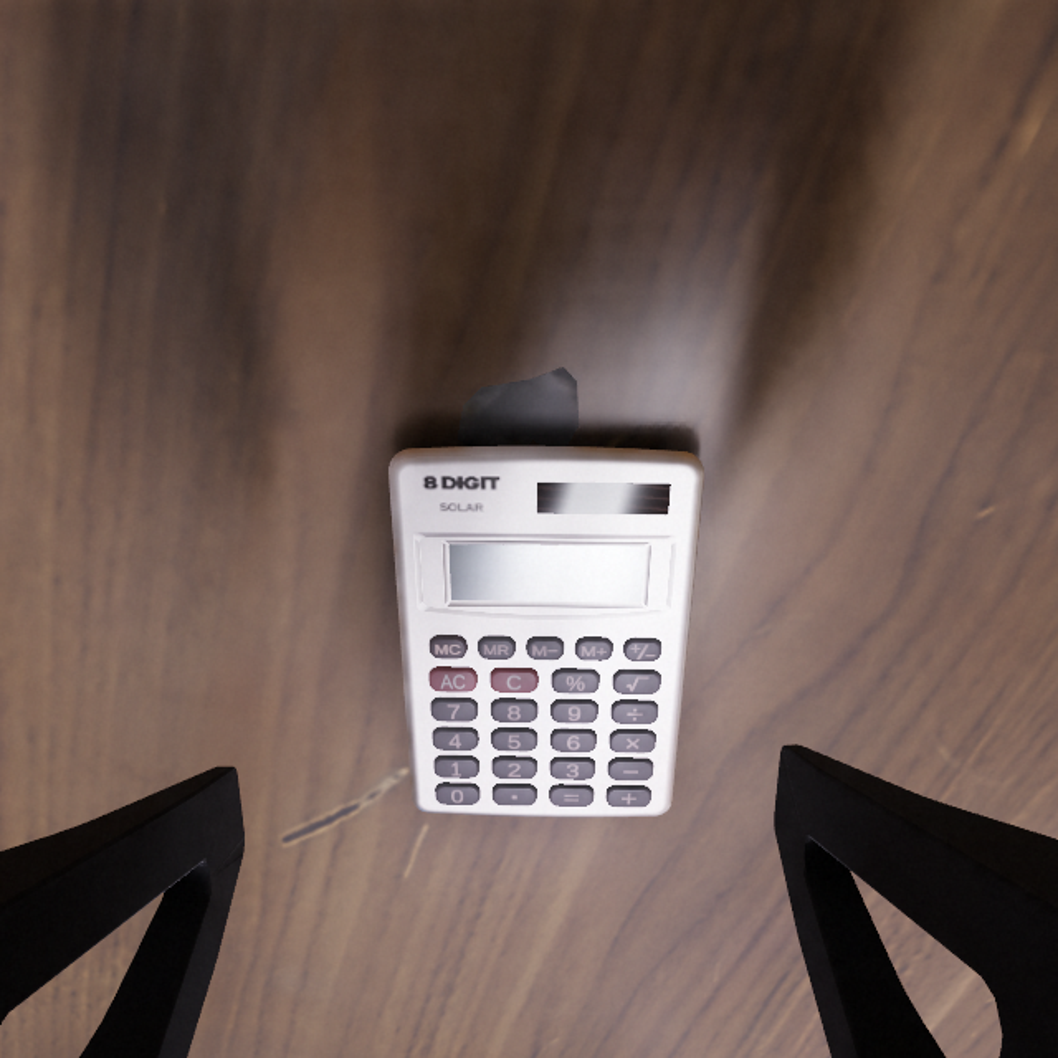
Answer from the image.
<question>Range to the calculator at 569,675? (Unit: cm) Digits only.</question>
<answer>19.1</answer>
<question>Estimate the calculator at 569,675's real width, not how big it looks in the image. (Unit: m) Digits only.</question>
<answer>0.057</answer>
